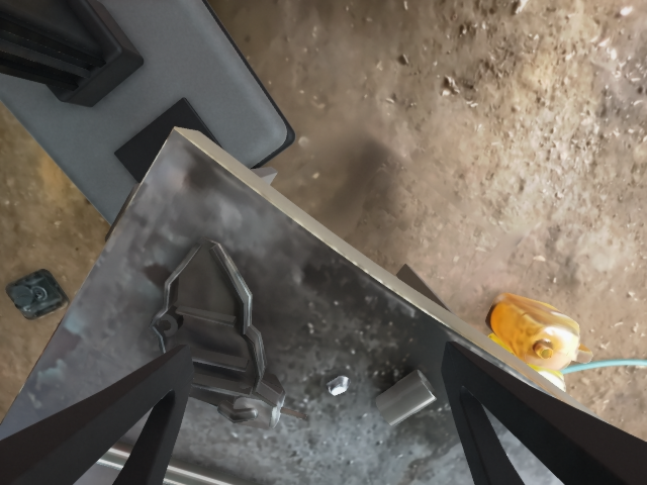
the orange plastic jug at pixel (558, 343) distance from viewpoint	819 millimetres
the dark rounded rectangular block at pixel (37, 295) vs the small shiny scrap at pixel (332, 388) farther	the dark rounded rectangular block
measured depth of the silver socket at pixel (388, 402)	228 millimetres
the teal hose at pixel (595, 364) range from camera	1063 millimetres
